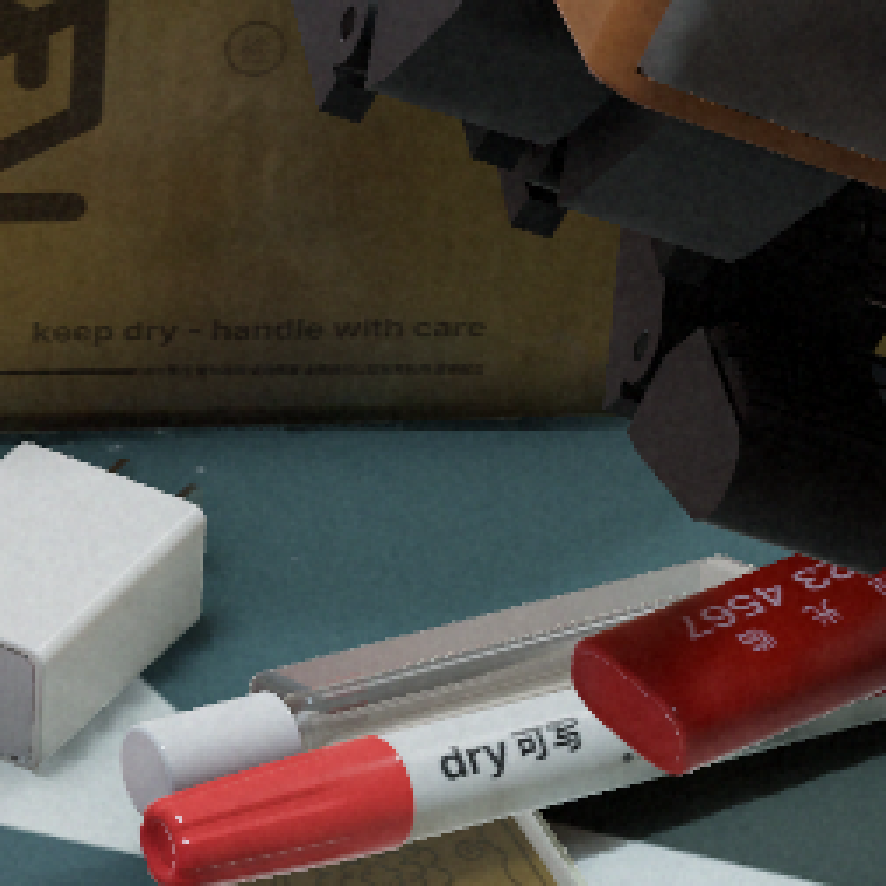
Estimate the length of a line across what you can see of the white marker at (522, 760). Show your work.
Real span: about 1.6 cm
Edges: (508, 703), (535, 808)
Apparent span = sqrt((535 - 508)^2 + (808 - 703)^2) = 108 px
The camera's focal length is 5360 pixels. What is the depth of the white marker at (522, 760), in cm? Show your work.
Distance = focal length * real span / apparent span = 5360 * 1.6 / 108 = 79.4 cm
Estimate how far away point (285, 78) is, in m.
0.844
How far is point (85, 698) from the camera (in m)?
0.806
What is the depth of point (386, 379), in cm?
88.0
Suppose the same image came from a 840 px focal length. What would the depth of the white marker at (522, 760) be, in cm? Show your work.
Distance = focal length * real span / apparent span = 840 * 1.6 / 108 = 12.4 cm
